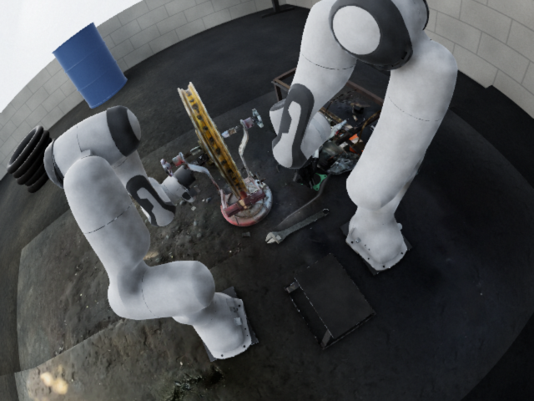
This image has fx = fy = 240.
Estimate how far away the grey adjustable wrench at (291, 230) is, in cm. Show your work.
Real size ≈ 21.9 cm
Opposite edges: (266, 242), (323, 217)
Size in the image = sqrt((323 - 266)^2 + (242 - 217)^2) = 62 px
Depth = focal length * real size / size in the image = 240 * 21.9 / 62 = 84.8 cm
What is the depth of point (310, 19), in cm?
32.0
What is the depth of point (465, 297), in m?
0.56
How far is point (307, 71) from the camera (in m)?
0.40
